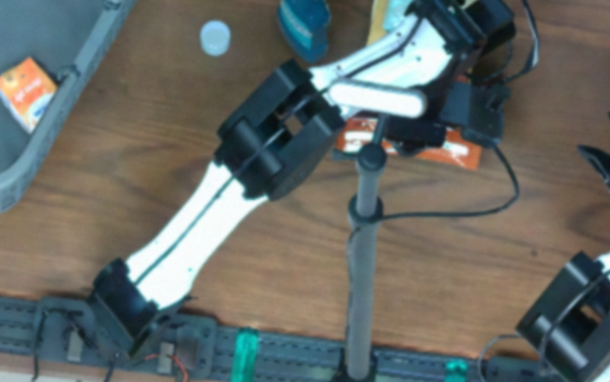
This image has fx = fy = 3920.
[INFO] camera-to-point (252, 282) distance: 4.37 m
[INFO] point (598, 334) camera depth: 3.89 m
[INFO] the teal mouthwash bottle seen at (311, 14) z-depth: 4.31 m
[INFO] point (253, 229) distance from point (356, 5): 0.29 m
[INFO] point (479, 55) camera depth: 4.17 m
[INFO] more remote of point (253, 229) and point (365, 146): Point (253, 229)
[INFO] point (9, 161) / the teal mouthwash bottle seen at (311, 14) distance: 0.38 m
